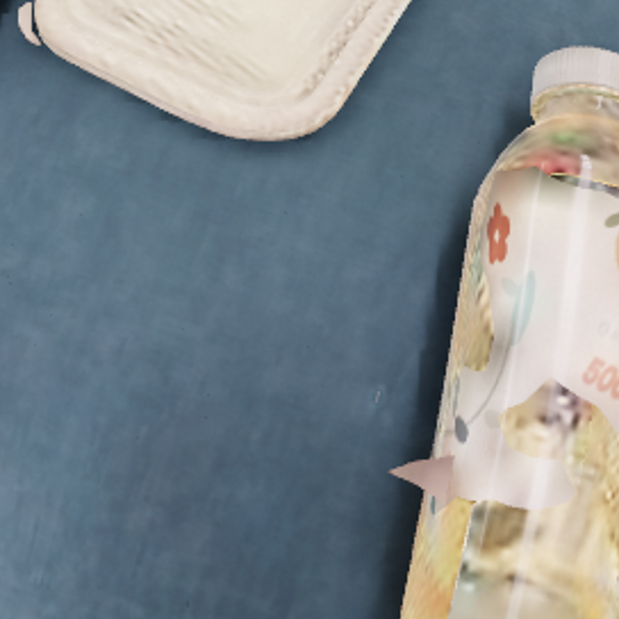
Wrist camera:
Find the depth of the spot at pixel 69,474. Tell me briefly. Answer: Somewhere near 8.0 inches.
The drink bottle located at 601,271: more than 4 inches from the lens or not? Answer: yes
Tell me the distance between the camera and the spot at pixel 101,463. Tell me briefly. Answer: 8.1 inches or so.
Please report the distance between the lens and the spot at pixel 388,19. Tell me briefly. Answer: Maybe 8.9 inches.
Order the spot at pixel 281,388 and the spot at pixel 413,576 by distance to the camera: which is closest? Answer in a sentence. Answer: The closer one is the spot at pixel 413,576.
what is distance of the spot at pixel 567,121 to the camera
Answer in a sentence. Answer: The depth is 6.9 inches.
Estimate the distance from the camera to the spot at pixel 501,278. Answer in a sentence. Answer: The spot at pixel 501,278 sits about 6.5 inches away.
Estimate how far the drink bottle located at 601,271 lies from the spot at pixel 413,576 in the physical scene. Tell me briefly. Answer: 3.7 inches or so.
